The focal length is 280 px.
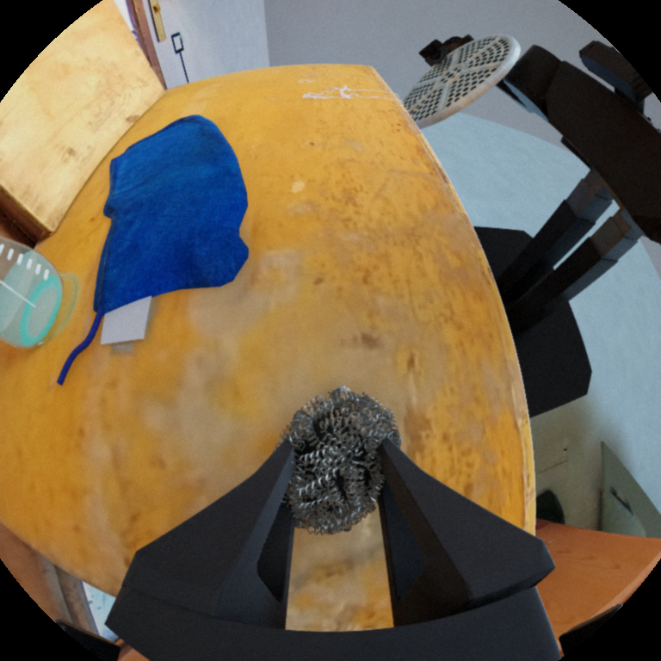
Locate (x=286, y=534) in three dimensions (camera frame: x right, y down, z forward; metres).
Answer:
(-0.015, 0.068, 0.074)

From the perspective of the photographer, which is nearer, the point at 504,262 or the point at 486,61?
the point at 486,61

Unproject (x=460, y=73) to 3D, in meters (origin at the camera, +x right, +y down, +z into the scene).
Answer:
(0.227, -0.446, 0.293)

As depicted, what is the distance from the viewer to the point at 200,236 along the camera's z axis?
16.3 centimetres

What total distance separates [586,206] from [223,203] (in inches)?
22.80

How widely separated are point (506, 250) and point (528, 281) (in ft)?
0.76

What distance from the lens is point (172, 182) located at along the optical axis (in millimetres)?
191

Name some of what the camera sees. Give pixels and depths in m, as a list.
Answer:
- blue cloth [166, 249]: 0.160 m
- grey perforated steamer insert [465, 54]: 0.300 m

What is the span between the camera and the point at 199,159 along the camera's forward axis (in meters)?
0.20

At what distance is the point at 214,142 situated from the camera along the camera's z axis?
0.21 meters

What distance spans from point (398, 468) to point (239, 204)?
0.19 m

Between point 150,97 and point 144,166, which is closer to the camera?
point 144,166

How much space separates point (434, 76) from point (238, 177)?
53.8cm

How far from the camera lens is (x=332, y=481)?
0.08 meters

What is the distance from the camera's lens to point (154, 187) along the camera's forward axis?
19.0 centimetres

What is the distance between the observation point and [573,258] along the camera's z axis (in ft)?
1.23

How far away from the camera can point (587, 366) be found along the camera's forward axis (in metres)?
0.60

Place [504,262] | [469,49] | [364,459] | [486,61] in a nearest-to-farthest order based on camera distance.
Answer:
[364,459] < [486,61] < [469,49] < [504,262]
